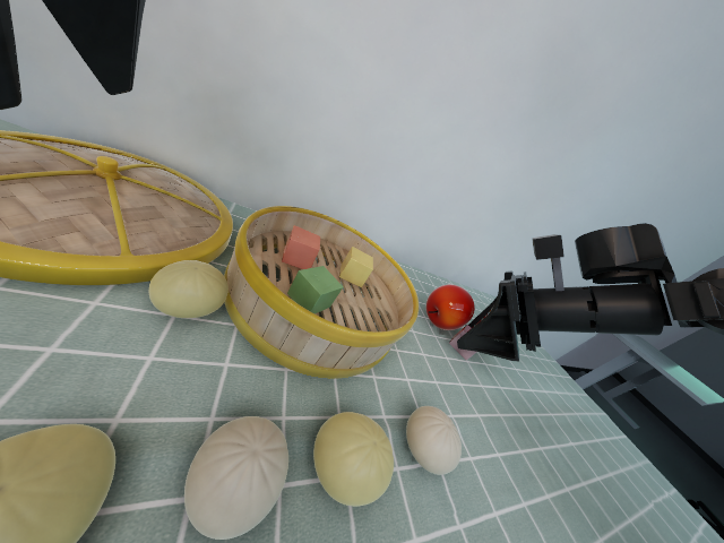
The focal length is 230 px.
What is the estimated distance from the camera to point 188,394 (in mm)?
156

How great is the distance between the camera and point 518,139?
1.358ft

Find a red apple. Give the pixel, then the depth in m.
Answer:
(446,310), 0.350 m

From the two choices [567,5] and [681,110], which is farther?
[681,110]

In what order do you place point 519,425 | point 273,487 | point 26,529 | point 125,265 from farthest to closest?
point 519,425 > point 125,265 > point 273,487 > point 26,529

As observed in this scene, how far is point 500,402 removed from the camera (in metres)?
0.33

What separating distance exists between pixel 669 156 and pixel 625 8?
404 millimetres

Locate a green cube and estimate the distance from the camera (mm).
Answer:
(319,283), 220 mm

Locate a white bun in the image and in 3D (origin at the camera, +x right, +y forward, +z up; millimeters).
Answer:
(235, 505), at (-59, 108, -110)

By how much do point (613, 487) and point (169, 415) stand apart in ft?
1.74

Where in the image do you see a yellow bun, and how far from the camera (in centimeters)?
(346, 445), 15.0 centimeters

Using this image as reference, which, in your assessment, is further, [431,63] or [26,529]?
[431,63]

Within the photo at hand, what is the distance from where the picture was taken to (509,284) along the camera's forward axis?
0.28 m

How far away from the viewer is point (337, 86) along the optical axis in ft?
1.00

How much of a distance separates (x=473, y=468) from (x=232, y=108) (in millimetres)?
489

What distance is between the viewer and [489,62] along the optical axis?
32.9cm

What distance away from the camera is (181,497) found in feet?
0.40

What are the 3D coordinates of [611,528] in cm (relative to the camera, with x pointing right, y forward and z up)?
(27.6, 25.5, -28.4)

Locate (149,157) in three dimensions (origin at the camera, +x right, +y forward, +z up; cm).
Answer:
(-28.1, 30.5, 15.1)

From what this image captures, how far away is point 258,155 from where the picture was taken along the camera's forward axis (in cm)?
33.3

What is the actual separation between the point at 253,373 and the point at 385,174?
0.35 m
